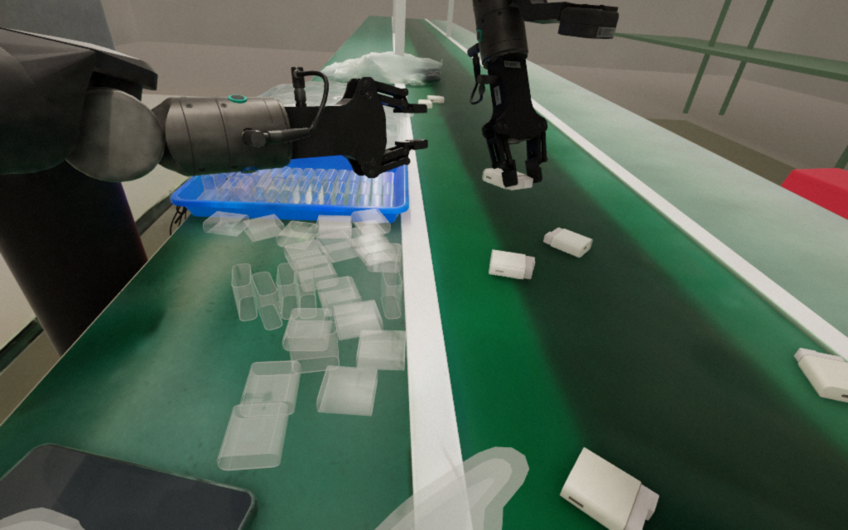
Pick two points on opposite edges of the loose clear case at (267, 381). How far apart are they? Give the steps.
True size ~ 4.2 cm
Opposite edges: (247, 377), (298, 388)
Size in the image = sqrt((298 - 247)**2 + (388 - 377)**2) = 52 px
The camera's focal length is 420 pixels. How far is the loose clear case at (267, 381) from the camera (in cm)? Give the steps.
Distance from the camera = focal length * true size / size in the image = 420 * 4.2 / 52 = 33.9 cm
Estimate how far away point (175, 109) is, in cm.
29.3
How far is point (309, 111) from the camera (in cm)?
35.6
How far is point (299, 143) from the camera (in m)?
0.359
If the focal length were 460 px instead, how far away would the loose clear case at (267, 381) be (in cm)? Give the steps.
Distance from the camera = focal length * true size / size in the image = 460 * 4.2 / 52 = 37.2 cm
